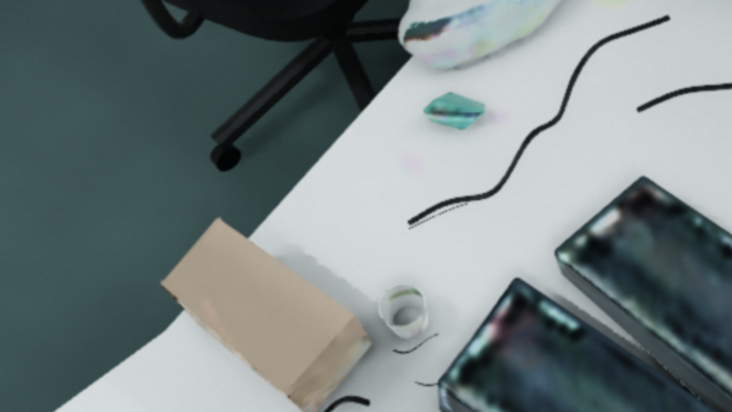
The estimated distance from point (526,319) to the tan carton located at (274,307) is 23 cm.
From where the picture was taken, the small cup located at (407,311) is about 100 cm away.
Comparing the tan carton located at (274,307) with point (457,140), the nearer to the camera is the tan carton located at (274,307).
